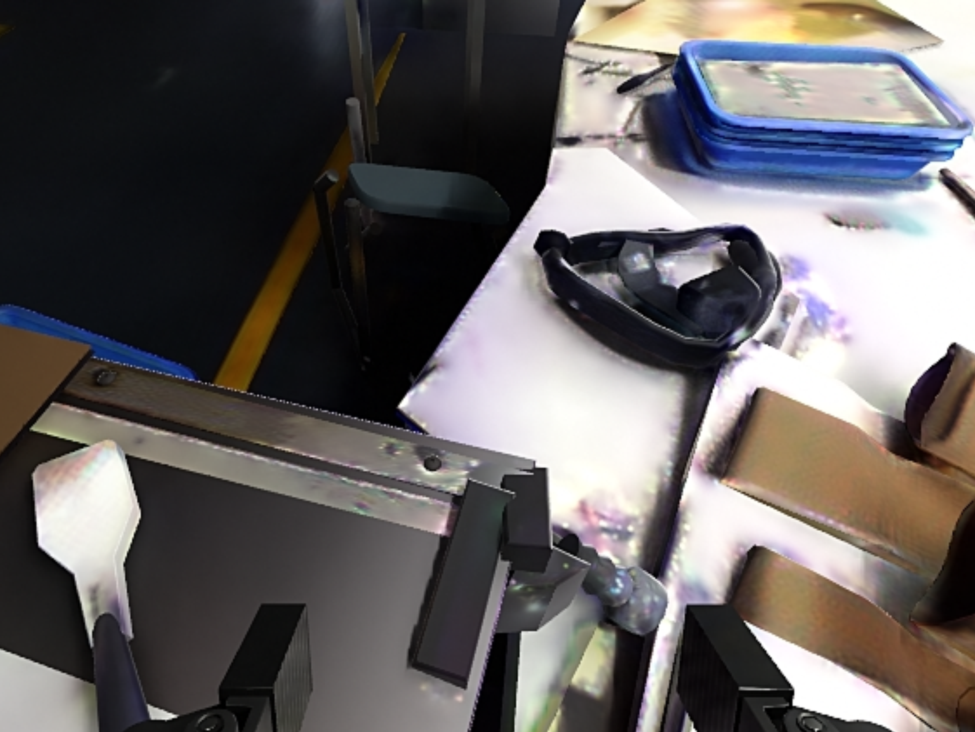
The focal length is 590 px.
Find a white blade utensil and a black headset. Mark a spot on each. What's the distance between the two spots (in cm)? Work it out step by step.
White blade utensil: pixel (105, 517), depth ≈ 25.2 cm
Black headset: pixel (753, 266), depth ≈ 46.9 cm
Gap across the image ≈ 41.7 cm
Depth gap = 46.9 - 25.2 = 21.7 cm
Straight-line distance = sqrt(gap across the image^2 + depth gap^2) = sqrt(41.7^2 + 21.7^2) = 47.0 cm
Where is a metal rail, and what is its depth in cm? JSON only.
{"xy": [188, 399], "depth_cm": 30.4}
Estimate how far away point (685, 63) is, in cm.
70.1
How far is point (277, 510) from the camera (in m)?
0.27
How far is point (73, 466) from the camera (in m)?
0.27
